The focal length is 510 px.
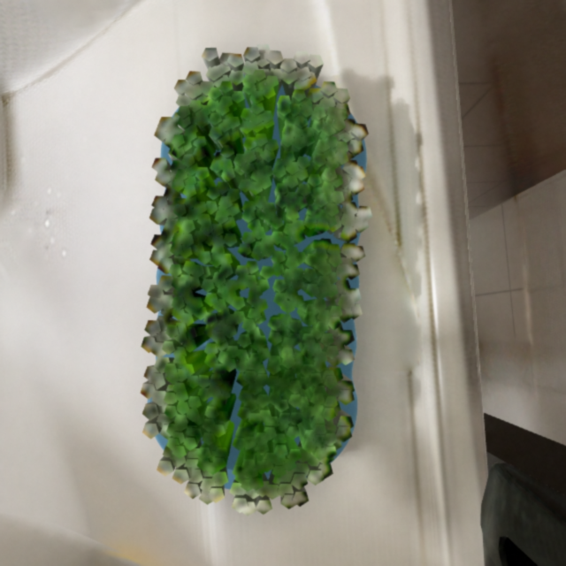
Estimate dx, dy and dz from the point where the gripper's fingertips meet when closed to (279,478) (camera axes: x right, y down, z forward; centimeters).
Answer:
(0.8, 1.4, 4.5)

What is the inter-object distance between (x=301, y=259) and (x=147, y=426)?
2.38 inches

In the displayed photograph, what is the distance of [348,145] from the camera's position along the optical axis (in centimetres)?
13.9

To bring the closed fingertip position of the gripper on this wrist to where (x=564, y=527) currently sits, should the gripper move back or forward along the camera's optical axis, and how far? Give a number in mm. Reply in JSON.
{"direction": "back", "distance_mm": 21}

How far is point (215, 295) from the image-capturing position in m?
0.134

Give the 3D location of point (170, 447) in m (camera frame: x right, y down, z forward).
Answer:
(-0.030, 0.043, 0.134)

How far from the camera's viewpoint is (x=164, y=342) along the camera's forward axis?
0.441 ft

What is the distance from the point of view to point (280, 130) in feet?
0.485

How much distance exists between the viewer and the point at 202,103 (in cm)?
13.9

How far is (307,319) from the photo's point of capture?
135 mm

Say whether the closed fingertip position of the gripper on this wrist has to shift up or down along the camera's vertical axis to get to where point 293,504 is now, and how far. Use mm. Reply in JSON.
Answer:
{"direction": "down", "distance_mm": 20}

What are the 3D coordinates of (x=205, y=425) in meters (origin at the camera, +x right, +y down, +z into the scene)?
(-0.020, 0.037, 0.134)

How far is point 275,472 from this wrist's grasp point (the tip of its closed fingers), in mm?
45

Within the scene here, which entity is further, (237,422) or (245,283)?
(237,422)

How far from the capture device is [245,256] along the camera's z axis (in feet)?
0.444

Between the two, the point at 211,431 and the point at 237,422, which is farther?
the point at 237,422

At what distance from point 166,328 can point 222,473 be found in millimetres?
42

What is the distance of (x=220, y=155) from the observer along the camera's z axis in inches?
5.38

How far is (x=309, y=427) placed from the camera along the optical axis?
136 mm

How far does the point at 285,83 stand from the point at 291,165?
0.079 feet

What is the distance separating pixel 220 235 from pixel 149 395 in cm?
4.7

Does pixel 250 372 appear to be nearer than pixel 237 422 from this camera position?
Yes

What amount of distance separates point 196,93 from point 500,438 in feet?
1.366

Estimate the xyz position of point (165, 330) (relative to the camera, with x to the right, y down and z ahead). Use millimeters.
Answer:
(-32, 13, 139)
